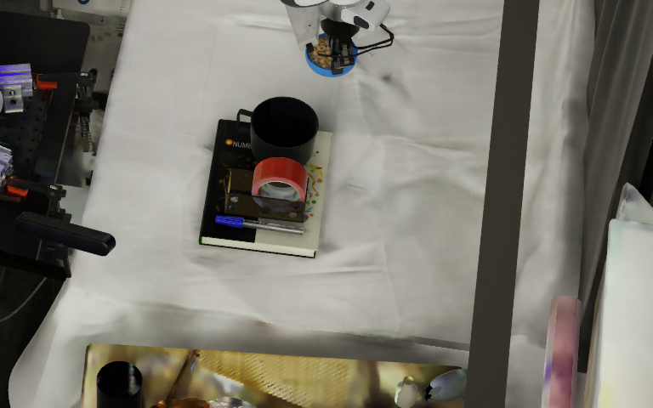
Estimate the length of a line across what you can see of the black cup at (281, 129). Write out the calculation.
True size ~ 15.1 cm
Opposite edges: (236, 126), (316, 132)
Apparent size = sqrt((316 - 236)**2 + (132 - 126)**2) = 80 px
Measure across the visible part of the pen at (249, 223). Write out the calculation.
True size ~ 16.0 cm
Opposite edges: (216, 218), (303, 233)
Apparent size = sqrt((303 - 216)**2 + (233 - 218)**2) = 88 px
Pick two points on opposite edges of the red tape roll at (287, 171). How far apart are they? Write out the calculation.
True size ~ 9.5 cm
Opposite edges: (254, 174), (306, 181)
Apparent size = sqrt((306 - 254)**2 + (181 - 174)**2) = 52 px
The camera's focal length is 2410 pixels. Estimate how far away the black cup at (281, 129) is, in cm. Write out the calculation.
Distance from the camera = focal length * true size / apparent size = 2410 * 15.1 / 80 = 454.9 cm
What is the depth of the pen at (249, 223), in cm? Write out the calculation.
Distance from the camera = focal length * true size / apparent size = 2410 * 16.0 / 88 = 438.2 cm
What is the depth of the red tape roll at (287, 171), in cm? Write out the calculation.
Distance from the camera = focal length * true size / apparent size = 2410 * 9.5 / 52 = 440.3 cm
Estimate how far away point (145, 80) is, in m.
4.623
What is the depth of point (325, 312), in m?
4.311
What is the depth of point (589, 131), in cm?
437.4
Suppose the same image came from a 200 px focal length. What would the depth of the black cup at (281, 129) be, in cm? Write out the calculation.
Distance from the camera = focal length * true size / apparent size = 200 * 15.1 / 80 = 37.8 cm
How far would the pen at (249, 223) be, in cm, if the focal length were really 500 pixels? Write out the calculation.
Distance from the camera = focal length * true size / apparent size = 500 * 16.0 / 88 = 90.9 cm
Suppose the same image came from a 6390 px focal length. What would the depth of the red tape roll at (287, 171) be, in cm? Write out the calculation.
Distance from the camera = focal length * true size / apparent size = 6390 * 9.5 / 52 = 1167.4 cm
